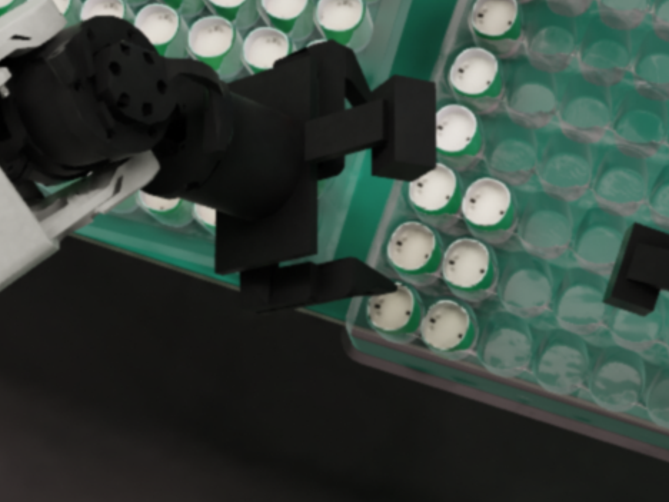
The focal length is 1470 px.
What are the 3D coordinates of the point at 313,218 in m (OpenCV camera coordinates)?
(-0.010, -0.016, 0.729)

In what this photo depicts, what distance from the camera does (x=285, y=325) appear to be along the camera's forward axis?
1.740 meters

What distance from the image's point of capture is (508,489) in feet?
5.376

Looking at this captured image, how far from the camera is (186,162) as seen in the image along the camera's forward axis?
69.5 centimetres

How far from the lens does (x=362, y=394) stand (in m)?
1.700

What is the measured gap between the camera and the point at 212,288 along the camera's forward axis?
1.770 meters

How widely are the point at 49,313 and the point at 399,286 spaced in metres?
0.968

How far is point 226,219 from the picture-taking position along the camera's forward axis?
76.5 cm

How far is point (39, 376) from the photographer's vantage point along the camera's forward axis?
1.783 m

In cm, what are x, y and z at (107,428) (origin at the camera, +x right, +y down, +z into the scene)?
(-27.0, 21.2, 174.9)

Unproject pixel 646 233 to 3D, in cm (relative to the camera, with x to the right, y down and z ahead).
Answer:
(16.5, -0.9, 78.1)

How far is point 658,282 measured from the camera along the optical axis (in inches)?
30.13

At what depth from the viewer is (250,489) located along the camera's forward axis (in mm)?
1696
